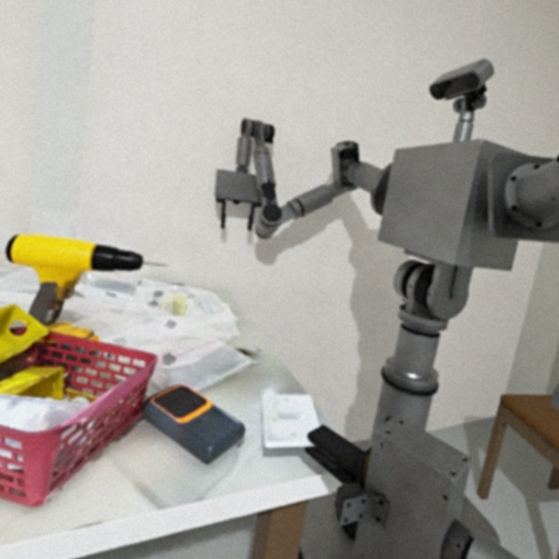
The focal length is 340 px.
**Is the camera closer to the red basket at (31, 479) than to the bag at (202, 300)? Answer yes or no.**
yes

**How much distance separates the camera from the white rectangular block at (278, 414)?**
48.5 centimeters

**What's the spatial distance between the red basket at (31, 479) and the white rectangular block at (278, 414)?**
24.9 centimeters

